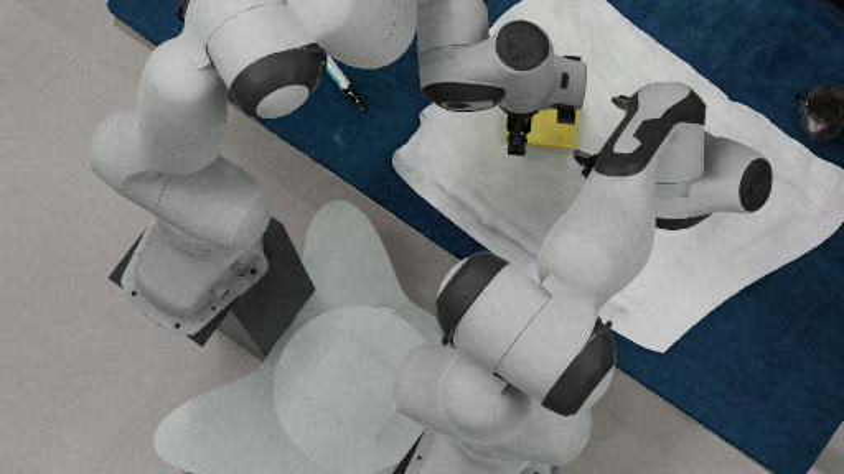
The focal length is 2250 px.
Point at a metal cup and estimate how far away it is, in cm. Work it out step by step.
Pixel: (813, 124)
Endpoints: (819, 85), (819, 141)
Apparent size = 141 − 85 = 56 px
Physical size ≈ 8.0 cm
Depth = focal length × physical size ÷ apparent size = 2250 × 8.0 ÷ 56 = 321.4 cm
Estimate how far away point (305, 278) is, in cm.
363.5
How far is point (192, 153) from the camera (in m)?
2.751
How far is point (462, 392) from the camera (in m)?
2.549
